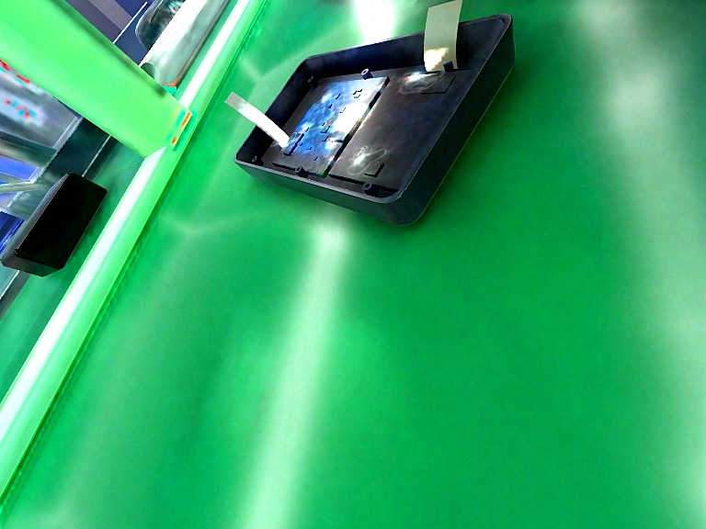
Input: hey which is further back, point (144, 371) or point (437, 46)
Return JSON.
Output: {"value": "point (144, 371)"}
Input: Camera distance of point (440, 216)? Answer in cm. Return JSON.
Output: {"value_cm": 9.4}
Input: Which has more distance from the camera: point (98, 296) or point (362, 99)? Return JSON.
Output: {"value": "point (98, 296)"}
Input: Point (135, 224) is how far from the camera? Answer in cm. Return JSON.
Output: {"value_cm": 23.2}
